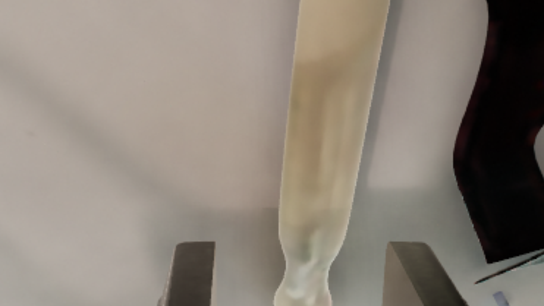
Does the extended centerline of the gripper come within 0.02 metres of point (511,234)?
No
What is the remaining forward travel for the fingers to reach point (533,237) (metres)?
Approximately 0.006 metres
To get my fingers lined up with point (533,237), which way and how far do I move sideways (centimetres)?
Right by 4.3 centimetres
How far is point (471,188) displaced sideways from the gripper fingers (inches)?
Right by 1.2 inches
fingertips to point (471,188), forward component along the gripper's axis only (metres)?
Approximately 0.005 metres
